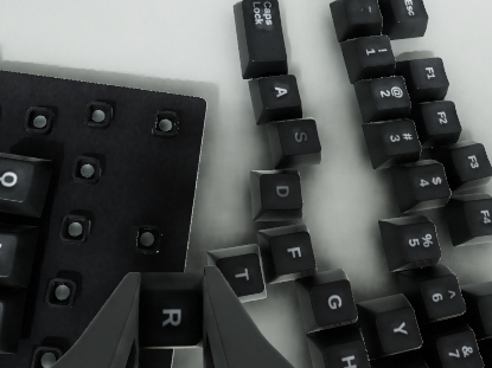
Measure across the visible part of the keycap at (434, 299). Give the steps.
Actual size ≈ 1.9 cm
Edge pixels: (426, 266), (439, 320)
Size in the image = √((439 - 426)² + (320 - 266)²) = 56 px
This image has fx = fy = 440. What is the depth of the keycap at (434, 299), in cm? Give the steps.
Distance from the camera = focal length × actual size / size in the image = 440 × 1.9 / 56 = 14.9 cm
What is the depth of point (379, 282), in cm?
16.2
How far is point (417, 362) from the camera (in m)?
0.14
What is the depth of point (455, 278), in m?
0.15
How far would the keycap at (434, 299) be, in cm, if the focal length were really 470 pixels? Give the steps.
Distance from the camera = focal length × actual size / size in the image = 470 × 1.9 / 56 = 15.9 cm
